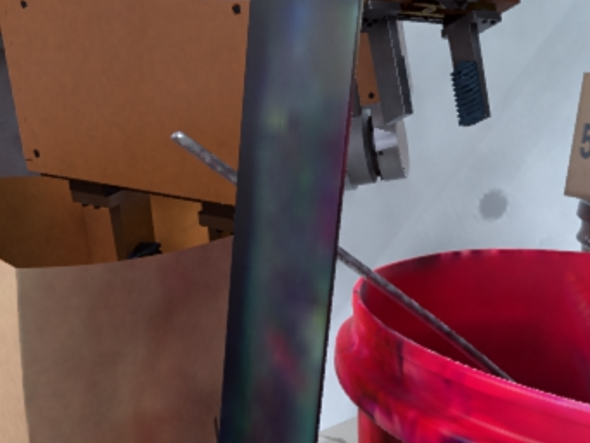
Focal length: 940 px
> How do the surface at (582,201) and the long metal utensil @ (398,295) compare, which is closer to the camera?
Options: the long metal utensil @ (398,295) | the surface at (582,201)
the long metal utensil @ (398,295)
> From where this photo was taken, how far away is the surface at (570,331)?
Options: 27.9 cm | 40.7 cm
40.7 cm
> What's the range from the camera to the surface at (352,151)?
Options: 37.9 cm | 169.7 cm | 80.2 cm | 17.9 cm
80.2 cm
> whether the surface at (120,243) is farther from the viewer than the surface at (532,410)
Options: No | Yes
Yes
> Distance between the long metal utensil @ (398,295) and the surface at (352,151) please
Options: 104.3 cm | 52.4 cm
52.4 cm
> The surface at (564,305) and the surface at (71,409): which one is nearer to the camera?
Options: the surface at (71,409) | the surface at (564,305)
the surface at (71,409)
